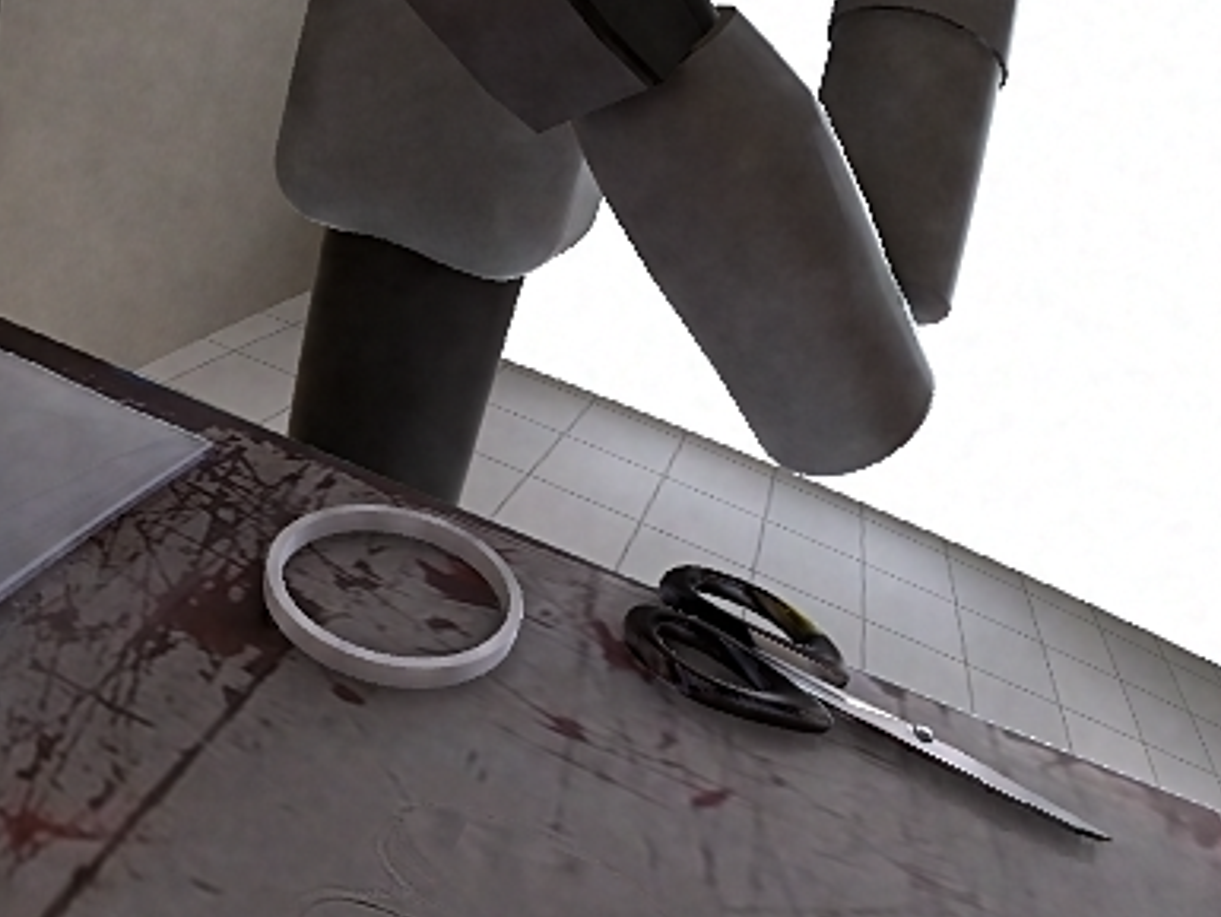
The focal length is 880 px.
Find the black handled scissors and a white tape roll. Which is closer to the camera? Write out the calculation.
Black handled scissors: pixel (788, 699), depth ~ 28.1 cm
White tape roll: pixel (391, 667), depth ~ 24.5 cm
Comparison: 24.5 < 28.1
Answer: white tape roll
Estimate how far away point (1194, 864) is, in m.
0.272
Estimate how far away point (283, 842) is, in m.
0.193
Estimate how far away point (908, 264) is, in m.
0.326
